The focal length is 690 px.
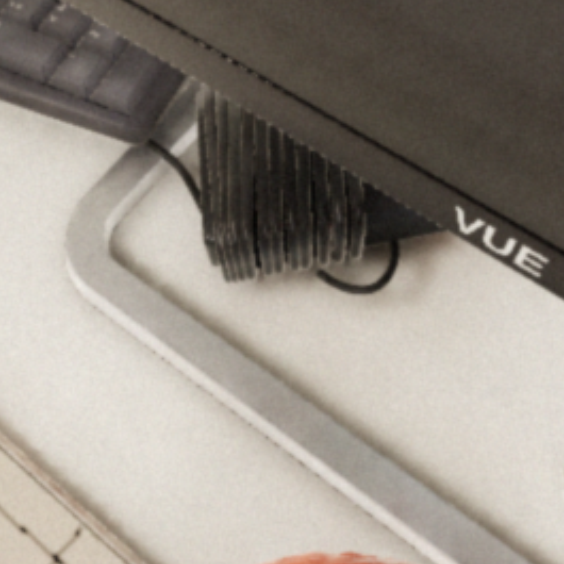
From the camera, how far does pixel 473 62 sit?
12.5 centimetres

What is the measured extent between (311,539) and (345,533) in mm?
11

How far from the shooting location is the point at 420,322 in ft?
0.802

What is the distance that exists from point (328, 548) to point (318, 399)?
0.160 feet

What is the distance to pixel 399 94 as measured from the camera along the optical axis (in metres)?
0.144

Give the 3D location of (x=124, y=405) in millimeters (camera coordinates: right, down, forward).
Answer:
(-54, 43, 236)

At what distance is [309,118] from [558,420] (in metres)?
0.134

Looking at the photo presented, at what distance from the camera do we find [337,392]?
0.769 ft

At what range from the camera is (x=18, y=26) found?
0.929 ft

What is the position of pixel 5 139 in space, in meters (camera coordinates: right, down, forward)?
(-0.112, -0.057, 0.289)

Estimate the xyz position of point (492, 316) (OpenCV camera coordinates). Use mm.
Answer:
(75, 12, 244)

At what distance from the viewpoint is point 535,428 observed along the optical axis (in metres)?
0.225

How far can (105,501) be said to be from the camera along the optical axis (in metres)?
0.222

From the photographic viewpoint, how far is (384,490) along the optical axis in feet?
0.686

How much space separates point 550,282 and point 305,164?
0.104m

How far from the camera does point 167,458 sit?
22.7cm

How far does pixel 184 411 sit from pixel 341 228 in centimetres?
8.2
